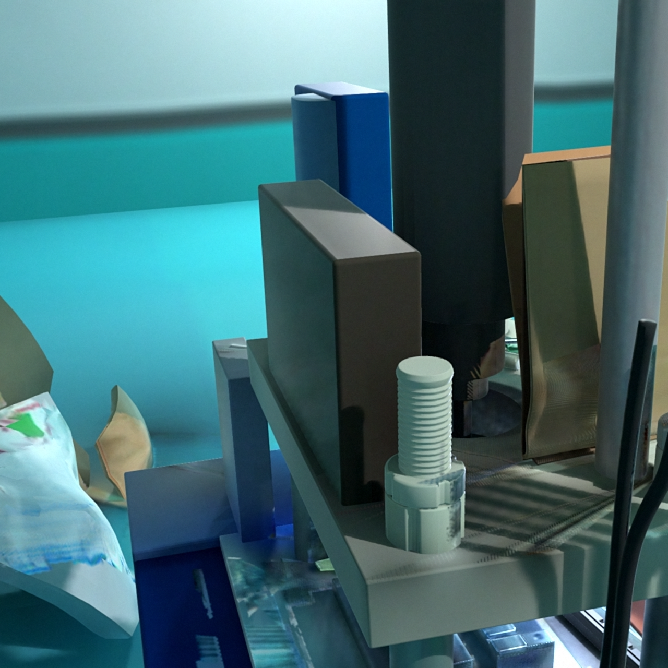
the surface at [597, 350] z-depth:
69.0 cm
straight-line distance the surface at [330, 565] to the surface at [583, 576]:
43.6 cm
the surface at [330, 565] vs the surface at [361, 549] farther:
The surface at [330, 565]
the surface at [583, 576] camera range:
60.5 cm
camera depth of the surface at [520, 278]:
70.0 cm
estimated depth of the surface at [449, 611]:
58.6 cm
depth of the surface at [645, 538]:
60.7 cm
